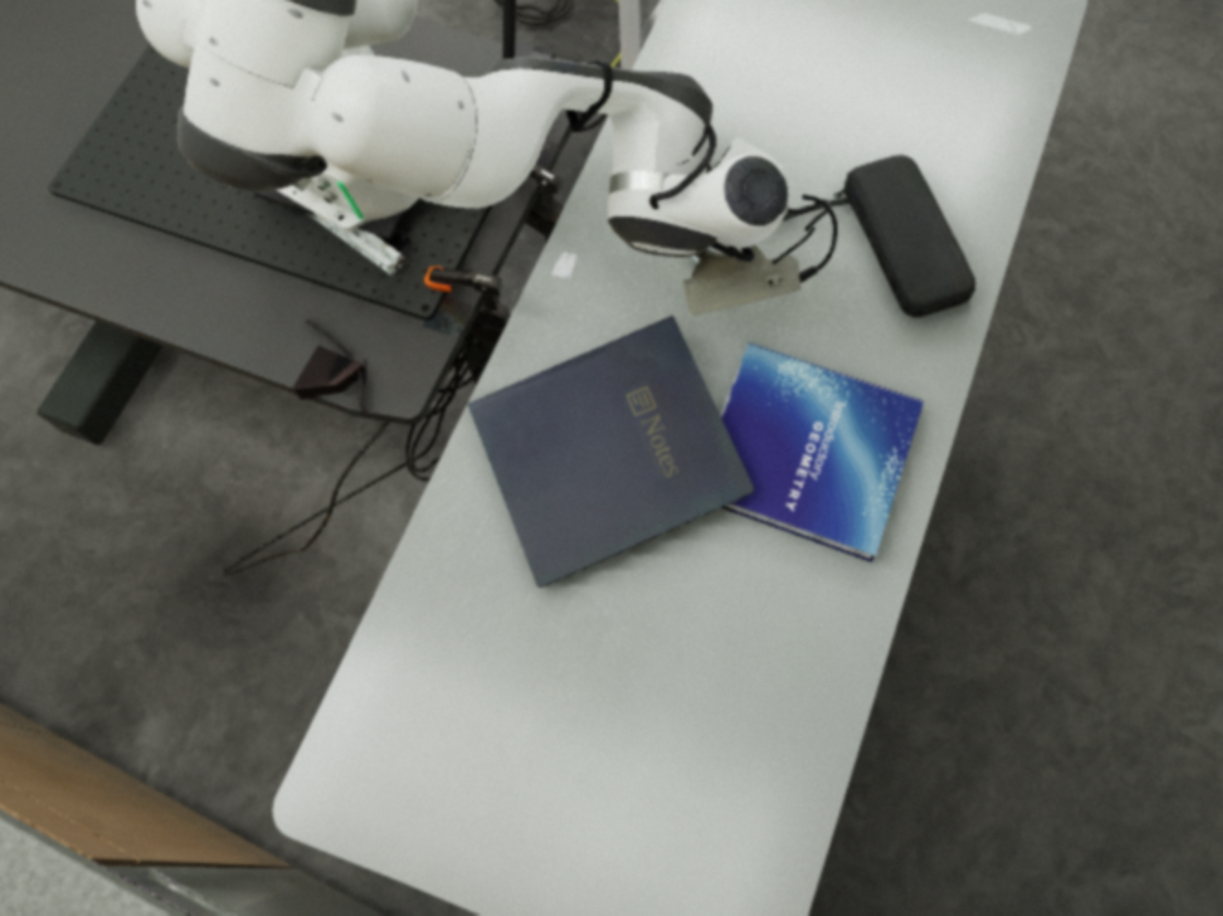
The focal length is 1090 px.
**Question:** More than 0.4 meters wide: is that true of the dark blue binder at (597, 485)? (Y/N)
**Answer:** N.

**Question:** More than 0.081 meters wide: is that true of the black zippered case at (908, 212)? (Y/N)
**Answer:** Y.

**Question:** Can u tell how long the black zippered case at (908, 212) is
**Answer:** Somewhere around 0.24 meters.

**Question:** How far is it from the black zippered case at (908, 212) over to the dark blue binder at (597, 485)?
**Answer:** Roughly 0.56 meters in a straight line.

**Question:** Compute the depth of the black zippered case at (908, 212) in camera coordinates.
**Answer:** It's about 1.47 meters away.

